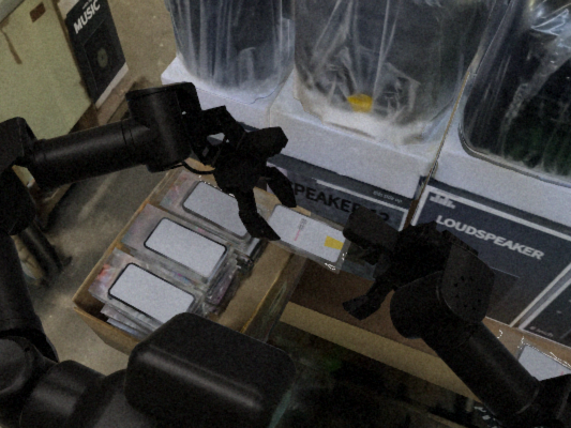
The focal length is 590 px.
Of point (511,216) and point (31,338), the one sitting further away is point (511,216).
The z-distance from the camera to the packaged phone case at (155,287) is 110.9 centimeters.
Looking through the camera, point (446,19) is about 77.8 centimeters away.
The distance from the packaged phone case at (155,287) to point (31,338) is 37.8 centimeters.
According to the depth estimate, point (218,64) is 106.0 centimeters from the camera.
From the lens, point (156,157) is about 89.0 centimeters away.
